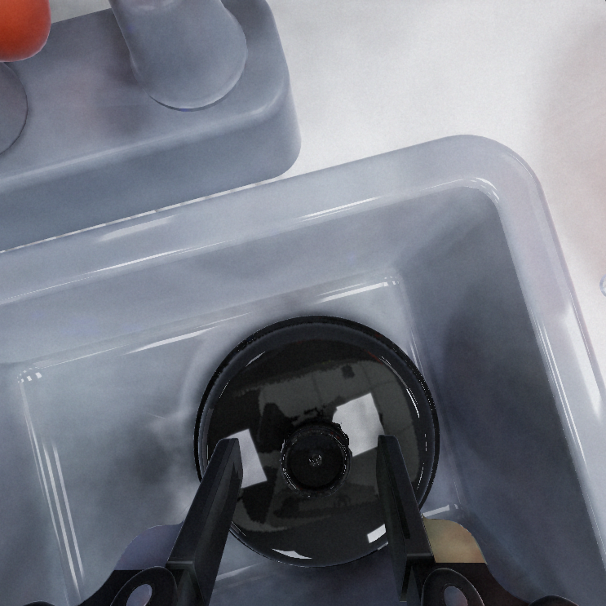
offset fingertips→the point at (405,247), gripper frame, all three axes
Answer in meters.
right 0.040 metres, then up 0.069 metres, then forward 0.044 metres

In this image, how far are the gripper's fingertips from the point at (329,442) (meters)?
0.014 metres

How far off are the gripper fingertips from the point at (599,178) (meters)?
0.128 metres

